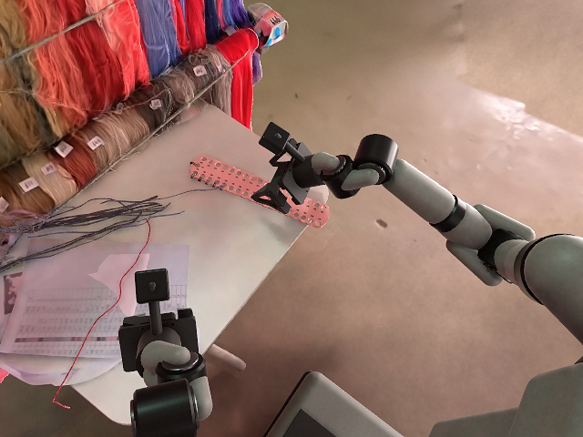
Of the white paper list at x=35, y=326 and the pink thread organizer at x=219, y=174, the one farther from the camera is the pink thread organizer.
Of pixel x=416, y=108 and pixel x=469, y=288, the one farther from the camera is pixel x=416, y=108.
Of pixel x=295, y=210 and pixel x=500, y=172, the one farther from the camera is pixel x=500, y=172.
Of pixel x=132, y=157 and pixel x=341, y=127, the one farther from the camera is pixel x=341, y=127.
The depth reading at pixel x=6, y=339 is 67.0 centimeters.
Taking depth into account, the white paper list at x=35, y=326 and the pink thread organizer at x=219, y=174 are 41.9 centimeters apart.
